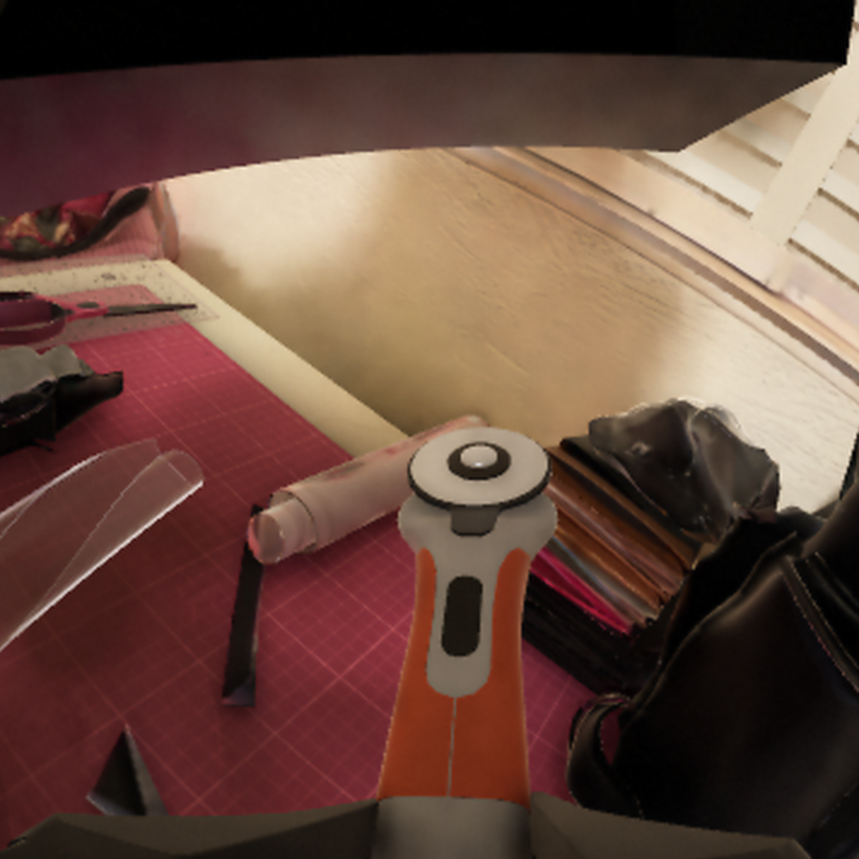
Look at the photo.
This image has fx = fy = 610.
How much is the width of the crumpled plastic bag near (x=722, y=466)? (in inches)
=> Around 3.5 in.
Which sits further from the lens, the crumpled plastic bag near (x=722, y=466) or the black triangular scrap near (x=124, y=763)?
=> The crumpled plastic bag.
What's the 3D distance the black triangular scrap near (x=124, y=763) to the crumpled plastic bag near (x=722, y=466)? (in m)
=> Around 0.310 m.
